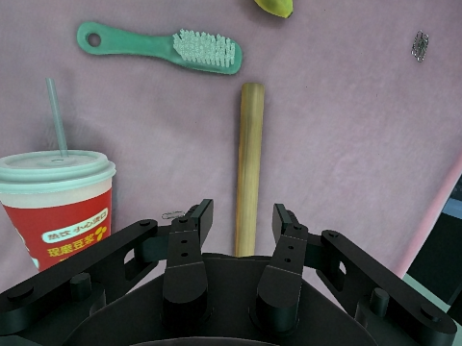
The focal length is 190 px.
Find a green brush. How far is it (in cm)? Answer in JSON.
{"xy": [132, 43], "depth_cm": 20.5}
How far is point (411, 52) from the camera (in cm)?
24.0
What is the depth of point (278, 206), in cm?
14.5
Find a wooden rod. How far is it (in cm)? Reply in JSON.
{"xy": [243, 192], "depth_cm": 22.4}
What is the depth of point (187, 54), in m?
0.198
